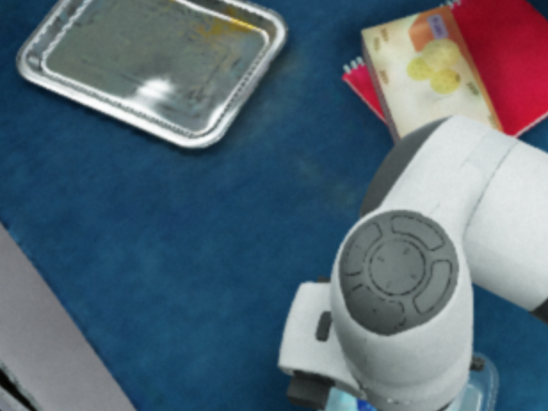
Q1. Measure the silver tray at column 185, row 77 to the spot at pixel column 267, row 50, straight line. Measure in cm.
A1. 9.1 cm.

Q2. The spot at pixel column 369, row 324 and the spot at pixel column 470, row 171: distance? Measure in cm.
A2. 11.6 cm.

Q3. The silver tray at column 185, row 77 vs the spot at pixel column 470, row 171, which is nearer the lens?
A3. The spot at pixel column 470, row 171.

Q4. If you measured straight from the spot at pixel column 214, row 72 to the spot at pixel column 410, row 121 with a ruler, what would you get? Measure in cm.
A4. 24.0 cm.

Q5. Do you think the spot at pixel column 449, row 177 or the spot at pixel column 267, row 50 is closer to the camera?
A5. The spot at pixel column 449, row 177.

Q6. Is the separation between the spot at pixel column 214, row 72 and the camera under 60 cm? (yes/no)
A6. No.

